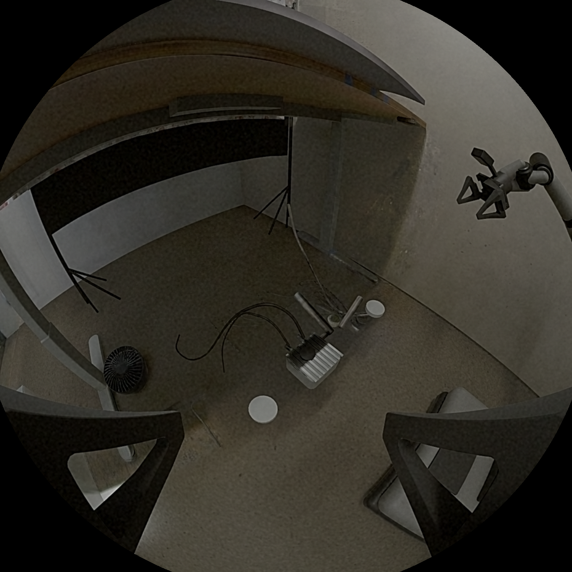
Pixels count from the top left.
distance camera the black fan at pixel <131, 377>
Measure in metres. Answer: 0.596 m
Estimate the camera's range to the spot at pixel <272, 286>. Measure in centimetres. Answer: 109.2 cm
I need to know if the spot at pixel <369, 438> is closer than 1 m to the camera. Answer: yes
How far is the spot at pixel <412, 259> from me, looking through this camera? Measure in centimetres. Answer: 93.7 cm
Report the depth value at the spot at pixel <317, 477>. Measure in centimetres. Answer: 46.0 cm
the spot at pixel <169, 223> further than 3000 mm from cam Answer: no
